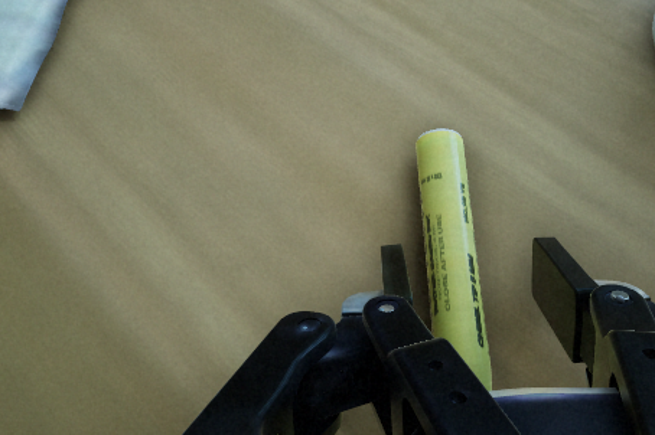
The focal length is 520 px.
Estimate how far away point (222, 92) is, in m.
0.229
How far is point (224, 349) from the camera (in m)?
0.174
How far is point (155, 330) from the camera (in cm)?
17.7
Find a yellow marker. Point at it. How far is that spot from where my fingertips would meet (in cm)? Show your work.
Where the fingertips would meet: at (465, 265), depth ≈ 17.3 cm
Yellow marker: at (458, 313), depth ≈ 16.0 cm
Ahead = object depth − fingertip depth = 16.0 − 17.3 = -1.3 cm
Right of the fingertips ≈ -0.5 cm
Down from the fingertips ≈ 1.2 cm
Straight-line distance = √(ahead² + right² + down²) = √((-1.3)² + (-0.5)² + 1.2²) = 1.8 cm
